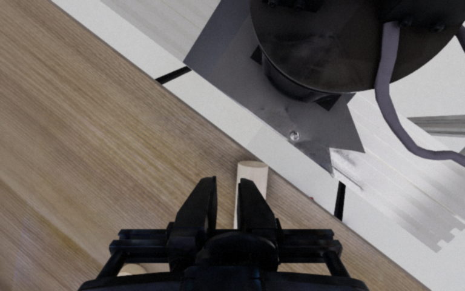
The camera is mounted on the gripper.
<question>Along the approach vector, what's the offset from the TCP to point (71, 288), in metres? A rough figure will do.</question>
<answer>0.07</answer>
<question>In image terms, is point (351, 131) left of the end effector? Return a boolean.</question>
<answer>False</answer>
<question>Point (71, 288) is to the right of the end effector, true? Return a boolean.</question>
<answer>False</answer>
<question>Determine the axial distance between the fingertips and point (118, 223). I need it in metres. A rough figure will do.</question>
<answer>0.08</answer>
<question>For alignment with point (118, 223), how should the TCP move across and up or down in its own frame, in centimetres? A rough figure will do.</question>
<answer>14 to the left / 10 down</answer>
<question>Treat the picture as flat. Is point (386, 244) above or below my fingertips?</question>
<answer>Below</answer>
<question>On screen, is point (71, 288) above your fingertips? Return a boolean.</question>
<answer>False</answer>
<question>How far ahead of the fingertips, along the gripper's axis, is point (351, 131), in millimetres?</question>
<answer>53</answer>
